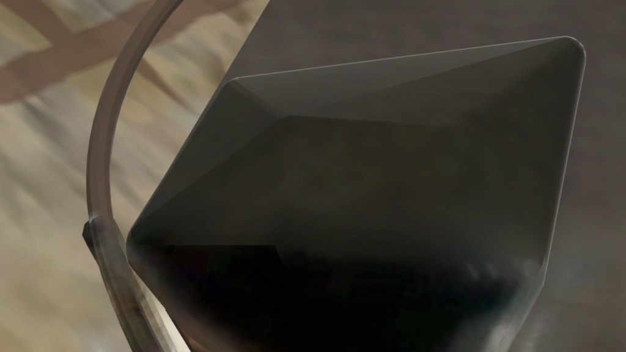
camera distance difference the surface at (160, 96) vs the dark faceted panel at (422, 244) = 109 cm.
real distance the surface at (290, 65) to the dark faceted panel at (422, 244) = 22 cm.
closer: the surface at (96, 169) or the surface at (290, 65) = The surface at (96, 169).
straight-line distance the surface at (327, 172) to the surface at (334, 126) = 3 cm.
the surface at (327, 172) camera depth = 62 cm.
the surface at (556, 96)-the surface at (24, 220) closer to camera = The surface at (556, 96).
the surface at (334, 126) distance from lens = 64 cm.
